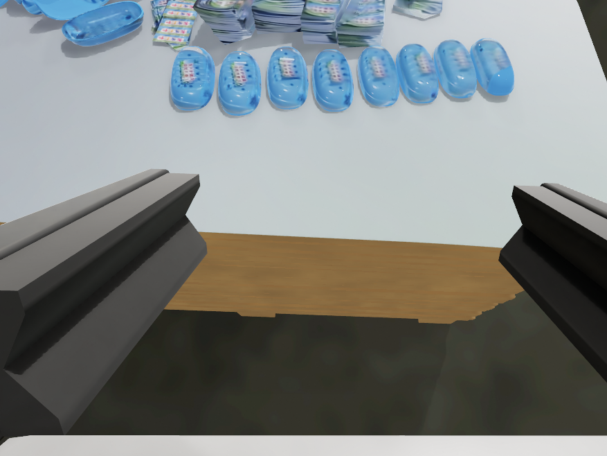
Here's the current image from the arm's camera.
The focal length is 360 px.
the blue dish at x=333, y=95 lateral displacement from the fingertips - left by 1.4 cm
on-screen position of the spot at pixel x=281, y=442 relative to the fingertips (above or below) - below
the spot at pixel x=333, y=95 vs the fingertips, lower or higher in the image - higher
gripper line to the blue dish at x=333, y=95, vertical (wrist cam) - up by 1.6 cm
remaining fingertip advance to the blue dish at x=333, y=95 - 42.9 cm
